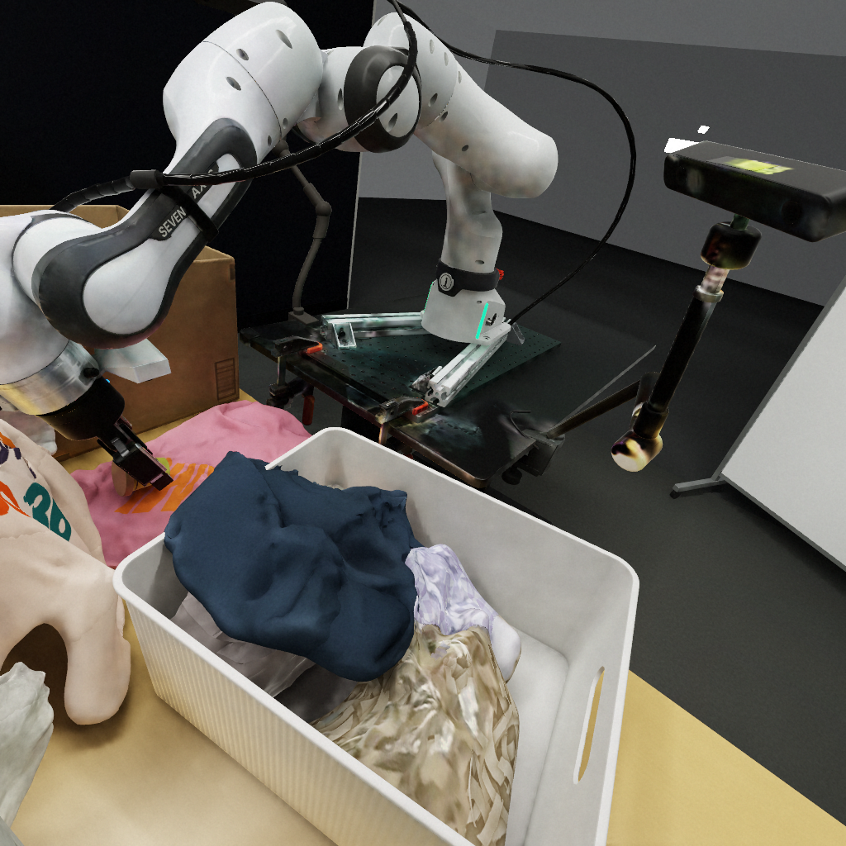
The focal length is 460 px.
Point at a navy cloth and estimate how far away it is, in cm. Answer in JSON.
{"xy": [359, 585], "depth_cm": 39.0}
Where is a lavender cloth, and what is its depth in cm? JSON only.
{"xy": [451, 594], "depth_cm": 46.9}
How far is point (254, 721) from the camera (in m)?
0.33
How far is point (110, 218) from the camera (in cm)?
88.4
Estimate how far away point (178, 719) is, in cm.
42.4
